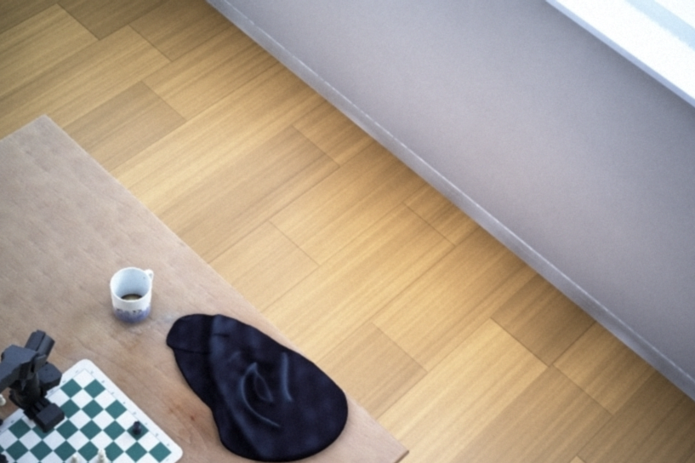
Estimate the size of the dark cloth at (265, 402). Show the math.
Real span ≈ 47.8 cm
Edges: (167, 345), (332, 442)
Span in the image = sqrt((332 - 167)^2 + (442 - 345)^2) = 191 px
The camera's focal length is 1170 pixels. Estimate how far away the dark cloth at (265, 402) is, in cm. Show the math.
Distance from the camera = focal length * real span / span in the image = 1170 * 47.8 / 191 = 292.8 cm
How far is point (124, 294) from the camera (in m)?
2.97
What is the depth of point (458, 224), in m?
4.19
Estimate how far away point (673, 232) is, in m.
3.53
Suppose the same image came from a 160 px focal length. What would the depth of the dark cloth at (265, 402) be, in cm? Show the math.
Distance from the camera = focal length * real span / span in the image = 160 * 47.8 / 191 = 40.0 cm
